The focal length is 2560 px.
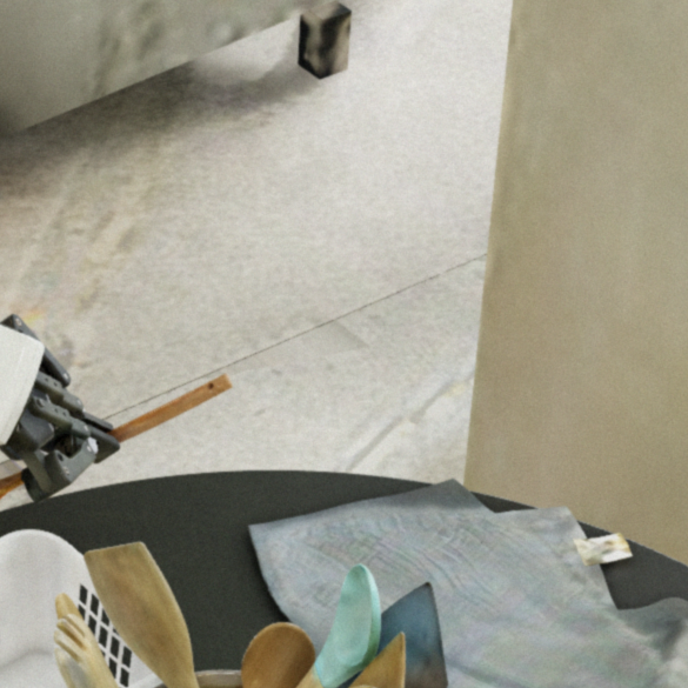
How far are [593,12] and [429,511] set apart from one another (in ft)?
1.848

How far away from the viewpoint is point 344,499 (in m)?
2.156

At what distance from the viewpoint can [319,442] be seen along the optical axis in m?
3.411

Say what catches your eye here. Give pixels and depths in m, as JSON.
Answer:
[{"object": "light brown spoon", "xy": [282, 642], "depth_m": 1.740}, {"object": "wooden fork", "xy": [97, 675], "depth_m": 1.626}, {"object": "teal utensil", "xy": [334, 669], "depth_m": 1.696}, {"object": "wooden spatula", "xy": [139, 585], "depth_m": 1.702}]

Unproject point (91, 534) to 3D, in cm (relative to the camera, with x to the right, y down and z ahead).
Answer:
(-20.8, 15.7, 210.4)

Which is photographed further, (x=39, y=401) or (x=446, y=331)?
(x=446, y=331)

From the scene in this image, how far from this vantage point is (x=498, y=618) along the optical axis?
2.036 m

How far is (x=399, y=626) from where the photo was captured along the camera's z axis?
5.506ft

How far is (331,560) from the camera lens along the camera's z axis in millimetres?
2081

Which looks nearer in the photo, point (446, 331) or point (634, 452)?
point (634, 452)

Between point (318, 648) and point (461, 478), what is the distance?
4.534ft

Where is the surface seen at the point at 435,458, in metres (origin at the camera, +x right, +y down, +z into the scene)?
(0.122, 0.152, 3.398)

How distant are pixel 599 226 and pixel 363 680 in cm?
96.3

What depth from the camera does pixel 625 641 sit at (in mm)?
2019

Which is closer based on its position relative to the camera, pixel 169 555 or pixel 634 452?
pixel 169 555

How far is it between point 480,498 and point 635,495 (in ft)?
1.663

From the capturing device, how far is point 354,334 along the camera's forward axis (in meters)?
3.609

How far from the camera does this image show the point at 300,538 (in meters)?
2.095
